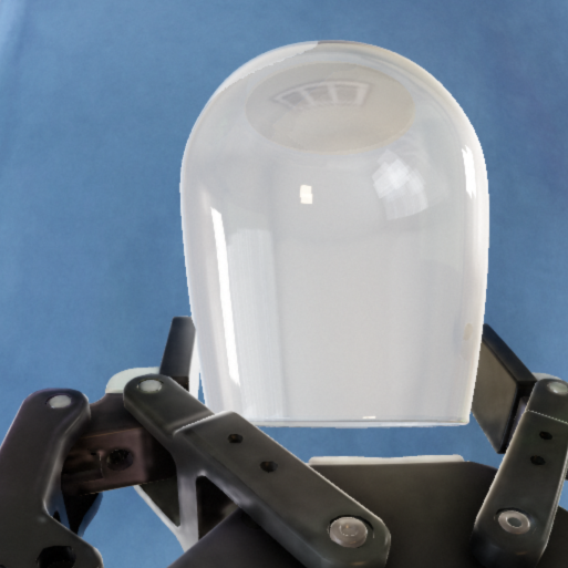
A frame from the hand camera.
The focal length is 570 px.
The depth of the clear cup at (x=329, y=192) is 12.4 centimeters.
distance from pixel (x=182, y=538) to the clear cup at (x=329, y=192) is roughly 7.9 centimeters
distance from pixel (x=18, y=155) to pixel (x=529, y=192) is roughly 23.9 centimeters
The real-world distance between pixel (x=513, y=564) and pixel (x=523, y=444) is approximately 2.8 centimeters.
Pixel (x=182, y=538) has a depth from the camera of 10.4 centimeters.
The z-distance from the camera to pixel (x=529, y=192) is 25.7 centimeters.
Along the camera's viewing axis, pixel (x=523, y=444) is 9.4 centimeters out.
